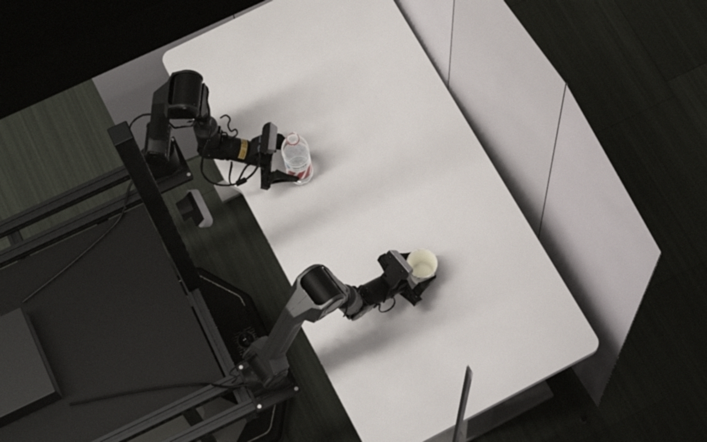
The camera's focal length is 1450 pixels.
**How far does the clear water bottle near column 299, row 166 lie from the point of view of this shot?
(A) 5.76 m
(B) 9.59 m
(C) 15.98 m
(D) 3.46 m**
D

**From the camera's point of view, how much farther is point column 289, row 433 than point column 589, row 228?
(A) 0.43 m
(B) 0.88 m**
B

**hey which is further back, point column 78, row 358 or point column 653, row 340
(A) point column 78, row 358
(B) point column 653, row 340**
B

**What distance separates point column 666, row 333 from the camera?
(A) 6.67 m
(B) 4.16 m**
B

